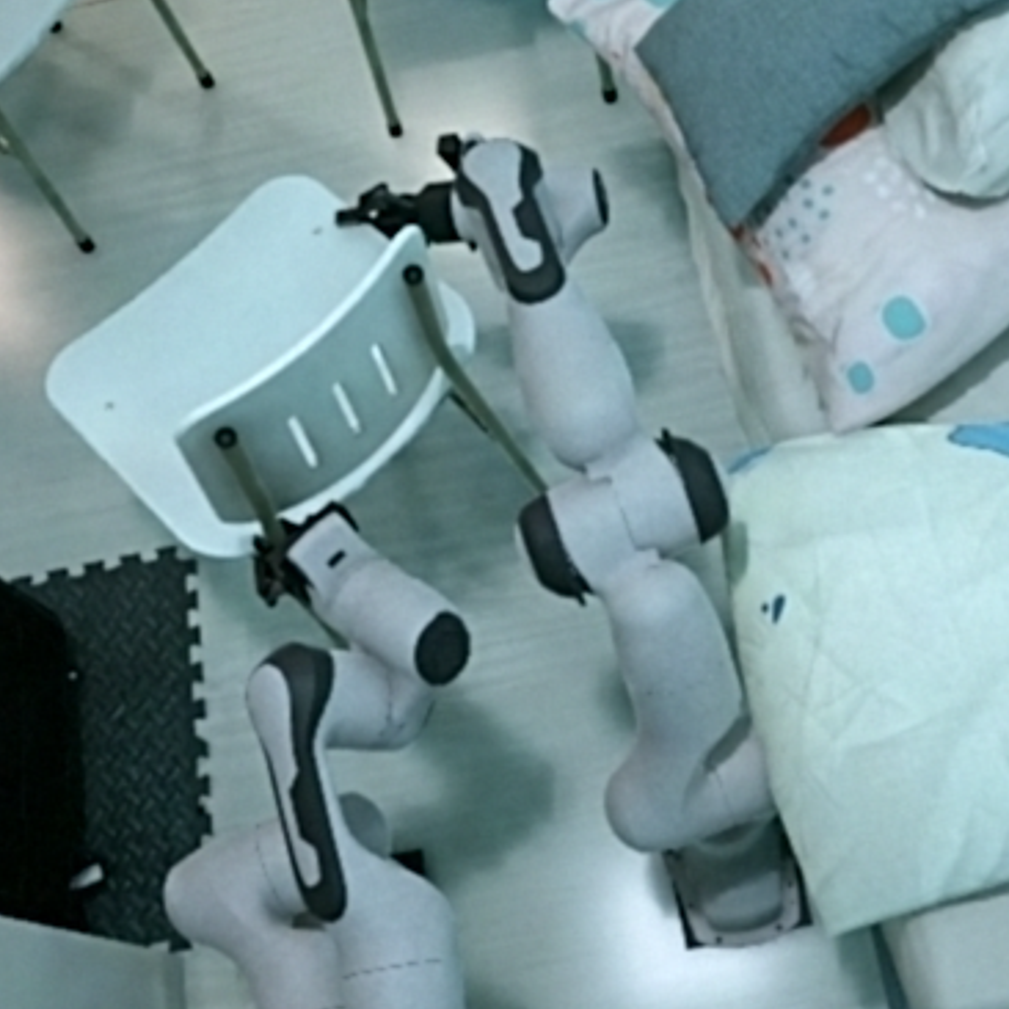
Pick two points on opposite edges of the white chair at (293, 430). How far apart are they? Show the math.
Real size ≈ 43.0 cm
Endpoints: (172, 532), (457, 294)
Size in the image = √((457 - 172)² + (532 - 294)²) = 371 px
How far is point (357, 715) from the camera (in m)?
1.23
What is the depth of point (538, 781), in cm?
182.0
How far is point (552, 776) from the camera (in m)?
1.82
